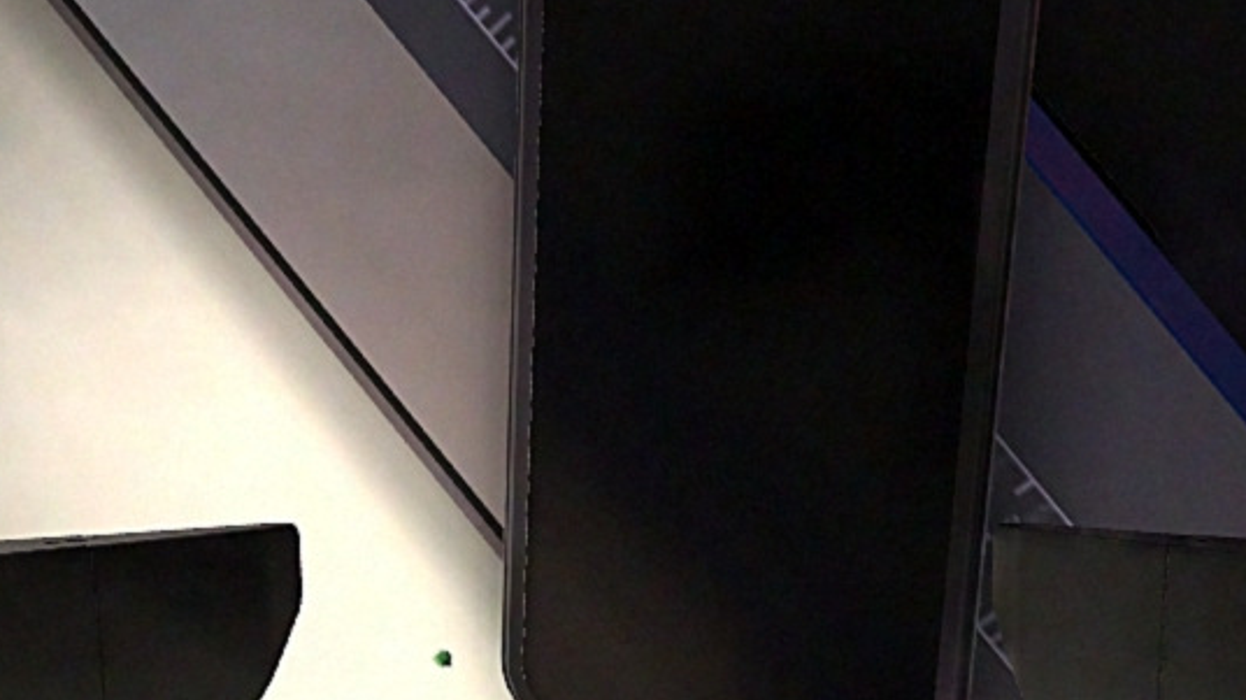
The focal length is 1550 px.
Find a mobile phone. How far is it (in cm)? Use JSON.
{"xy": [738, 417], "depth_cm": 24.7}
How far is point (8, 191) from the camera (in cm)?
29.4
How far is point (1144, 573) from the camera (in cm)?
14.0
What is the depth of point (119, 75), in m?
0.282
